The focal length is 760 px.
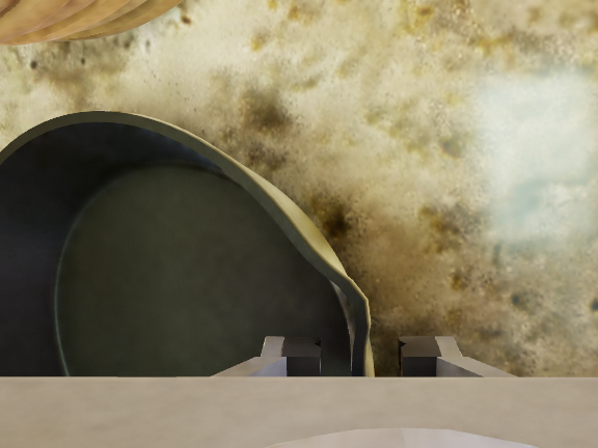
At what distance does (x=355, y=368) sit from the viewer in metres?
0.177

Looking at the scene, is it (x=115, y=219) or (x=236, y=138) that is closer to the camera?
(x=236, y=138)

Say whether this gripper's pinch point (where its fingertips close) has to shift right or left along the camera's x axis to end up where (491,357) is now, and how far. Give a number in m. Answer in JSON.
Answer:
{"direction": "right", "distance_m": 0.034}

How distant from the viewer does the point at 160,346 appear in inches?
9.85

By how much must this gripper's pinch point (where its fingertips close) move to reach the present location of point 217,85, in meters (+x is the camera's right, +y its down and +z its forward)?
(-0.040, -0.078, 0.021)

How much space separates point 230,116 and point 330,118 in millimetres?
34

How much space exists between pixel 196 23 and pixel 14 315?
12.1 centimetres

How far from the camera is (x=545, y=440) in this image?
12.3 cm

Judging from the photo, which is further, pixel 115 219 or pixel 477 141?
pixel 115 219

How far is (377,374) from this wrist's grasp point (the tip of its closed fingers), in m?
0.014

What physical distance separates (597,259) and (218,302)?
0.368 feet

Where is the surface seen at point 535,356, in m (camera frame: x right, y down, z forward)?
(0.059, 0.033, 0.188)

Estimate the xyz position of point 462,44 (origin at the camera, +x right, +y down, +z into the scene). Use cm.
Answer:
(4.0, -4.4, 18.3)

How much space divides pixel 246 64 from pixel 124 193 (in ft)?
0.201

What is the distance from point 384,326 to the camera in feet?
0.688

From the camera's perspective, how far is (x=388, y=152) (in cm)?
19.9

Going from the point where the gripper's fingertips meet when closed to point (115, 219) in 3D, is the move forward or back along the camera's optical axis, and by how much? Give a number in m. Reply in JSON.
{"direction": "forward", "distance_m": 0.047}

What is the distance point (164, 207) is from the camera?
0.238 m

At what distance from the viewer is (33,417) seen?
134 mm

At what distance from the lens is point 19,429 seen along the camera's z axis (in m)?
0.130

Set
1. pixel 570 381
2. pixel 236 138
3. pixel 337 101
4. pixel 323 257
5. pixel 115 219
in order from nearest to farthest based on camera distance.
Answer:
pixel 570 381 → pixel 323 257 → pixel 337 101 → pixel 236 138 → pixel 115 219

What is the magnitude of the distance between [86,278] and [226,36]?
3.89 inches

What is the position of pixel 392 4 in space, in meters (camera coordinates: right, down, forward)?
(0.024, -0.055, 0.191)

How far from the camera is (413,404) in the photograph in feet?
0.445

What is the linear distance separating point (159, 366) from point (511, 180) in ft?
0.436

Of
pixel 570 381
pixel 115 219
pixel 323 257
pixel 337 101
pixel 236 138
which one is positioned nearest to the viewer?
pixel 570 381

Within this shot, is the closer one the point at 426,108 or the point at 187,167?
the point at 426,108
